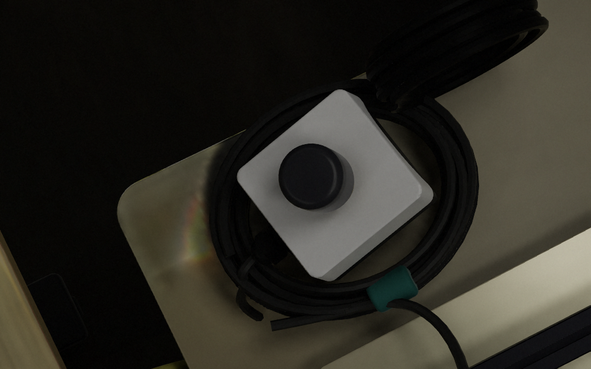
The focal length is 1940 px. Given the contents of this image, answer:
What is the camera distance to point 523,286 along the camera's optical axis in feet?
3.630

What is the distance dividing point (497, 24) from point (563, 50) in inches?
5.32

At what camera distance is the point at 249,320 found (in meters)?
1.125

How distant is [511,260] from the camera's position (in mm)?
1125

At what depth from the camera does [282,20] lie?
1951mm

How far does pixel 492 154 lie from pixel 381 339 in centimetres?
12.7

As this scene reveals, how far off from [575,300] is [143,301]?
878mm

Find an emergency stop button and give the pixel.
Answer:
(361,196)

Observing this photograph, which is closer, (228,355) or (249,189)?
(249,189)

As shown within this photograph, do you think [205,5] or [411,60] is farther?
[205,5]

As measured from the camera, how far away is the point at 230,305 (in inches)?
44.32

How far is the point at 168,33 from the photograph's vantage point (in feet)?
6.401

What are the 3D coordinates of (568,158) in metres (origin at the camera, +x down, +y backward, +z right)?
(-0.015, -1.130, 0.159)

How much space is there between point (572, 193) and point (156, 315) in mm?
859

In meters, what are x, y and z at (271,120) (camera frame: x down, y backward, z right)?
(-0.036, -1.096, -0.014)

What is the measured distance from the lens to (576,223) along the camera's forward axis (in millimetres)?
1126

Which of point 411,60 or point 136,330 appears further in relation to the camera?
point 136,330

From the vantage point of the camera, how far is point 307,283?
3.536 ft
